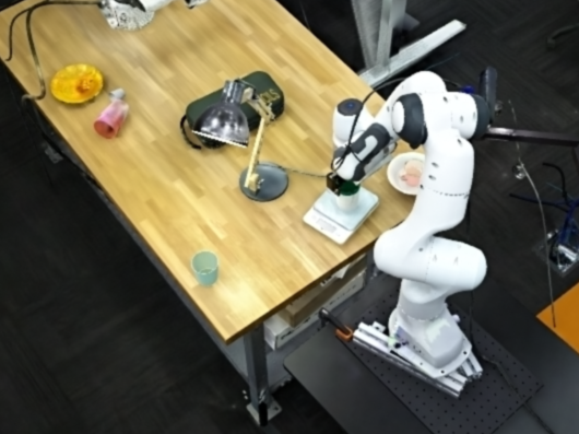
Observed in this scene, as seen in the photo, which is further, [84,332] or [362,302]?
[84,332]

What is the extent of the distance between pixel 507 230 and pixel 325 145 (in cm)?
103.0

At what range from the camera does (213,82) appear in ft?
9.881

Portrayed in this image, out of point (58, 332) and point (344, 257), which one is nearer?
point (344, 257)

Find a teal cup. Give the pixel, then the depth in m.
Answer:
[209, 271], 2.599 m

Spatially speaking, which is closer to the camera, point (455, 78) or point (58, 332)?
point (58, 332)

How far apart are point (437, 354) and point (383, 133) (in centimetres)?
55.9

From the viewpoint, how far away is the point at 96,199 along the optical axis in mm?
3641

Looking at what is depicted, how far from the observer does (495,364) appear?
2.327 metres

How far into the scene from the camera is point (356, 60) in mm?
4037

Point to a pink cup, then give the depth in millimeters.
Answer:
[101,127], 2890 millimeters

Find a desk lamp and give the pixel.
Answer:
[261, 182]

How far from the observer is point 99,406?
314.8 centimetres

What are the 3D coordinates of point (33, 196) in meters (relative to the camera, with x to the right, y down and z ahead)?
(-1.028, -0.083, 3.657)

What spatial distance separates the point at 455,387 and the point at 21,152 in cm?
227.3

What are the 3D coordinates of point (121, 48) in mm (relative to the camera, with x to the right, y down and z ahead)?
(-573, -575, 3108)

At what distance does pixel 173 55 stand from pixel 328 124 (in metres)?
0.606

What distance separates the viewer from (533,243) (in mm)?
3478

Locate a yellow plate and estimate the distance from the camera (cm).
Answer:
(66, 90), 299.8 cm

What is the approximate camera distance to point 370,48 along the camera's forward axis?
407.7 cm

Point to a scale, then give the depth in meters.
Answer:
[329, 221], 2.668 meters

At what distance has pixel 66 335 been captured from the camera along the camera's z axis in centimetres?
330.5
